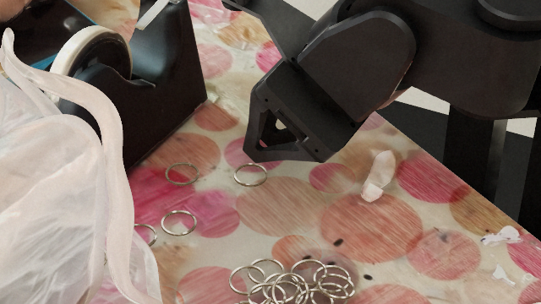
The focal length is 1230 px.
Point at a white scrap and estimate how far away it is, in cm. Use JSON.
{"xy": [510, 231], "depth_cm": 84.9}
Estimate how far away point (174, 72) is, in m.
0.916
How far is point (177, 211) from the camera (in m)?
0.860
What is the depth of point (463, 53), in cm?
71.1
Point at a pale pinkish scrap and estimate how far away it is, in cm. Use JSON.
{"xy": [381, 175], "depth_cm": 88.9}
